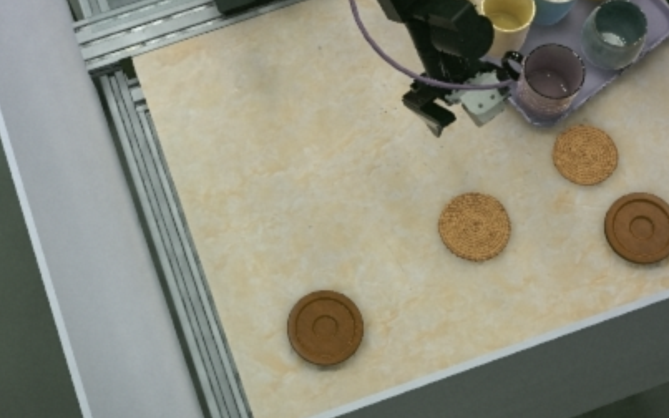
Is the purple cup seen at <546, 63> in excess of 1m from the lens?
yes
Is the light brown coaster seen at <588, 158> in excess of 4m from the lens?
no
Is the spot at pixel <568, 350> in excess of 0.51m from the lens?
yes
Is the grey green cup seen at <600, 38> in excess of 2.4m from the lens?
no
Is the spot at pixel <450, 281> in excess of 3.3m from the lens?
no
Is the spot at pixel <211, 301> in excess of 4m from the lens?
no
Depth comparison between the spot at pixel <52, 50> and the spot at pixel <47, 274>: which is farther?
the spot at pixel <52, 50>
